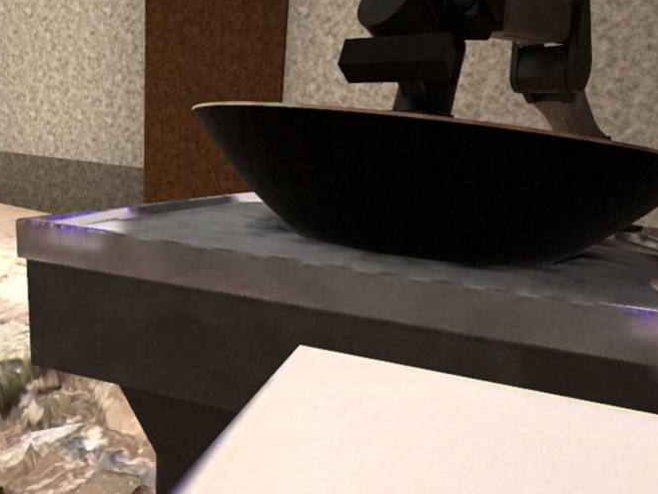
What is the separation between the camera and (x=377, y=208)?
0.357 metres

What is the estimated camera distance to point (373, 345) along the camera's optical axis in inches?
11.83

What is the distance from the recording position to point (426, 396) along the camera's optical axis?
0.393ft

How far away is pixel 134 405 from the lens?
0.392 meters

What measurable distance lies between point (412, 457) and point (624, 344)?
220 millimetres

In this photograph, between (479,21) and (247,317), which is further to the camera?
(479,21)

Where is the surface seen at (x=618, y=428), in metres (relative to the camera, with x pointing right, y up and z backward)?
(0.072, -0.045, -0.112)

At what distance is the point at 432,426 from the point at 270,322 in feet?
0.726

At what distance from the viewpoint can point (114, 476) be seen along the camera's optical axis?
113.4 cm

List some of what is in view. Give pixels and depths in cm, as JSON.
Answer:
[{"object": "large wok", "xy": [488, 220], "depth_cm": 34.3}]

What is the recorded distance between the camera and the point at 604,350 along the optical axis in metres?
0.259

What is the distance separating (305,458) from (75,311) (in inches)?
13.03

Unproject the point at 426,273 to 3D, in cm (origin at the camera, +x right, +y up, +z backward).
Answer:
(7.2, -1.9, -33.9)

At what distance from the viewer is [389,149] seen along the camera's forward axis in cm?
30.9

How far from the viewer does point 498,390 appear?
12.7 centimetres

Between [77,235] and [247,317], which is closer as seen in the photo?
[247,317]

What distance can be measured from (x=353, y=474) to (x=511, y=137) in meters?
0.250

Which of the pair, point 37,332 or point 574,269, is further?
point 574,269
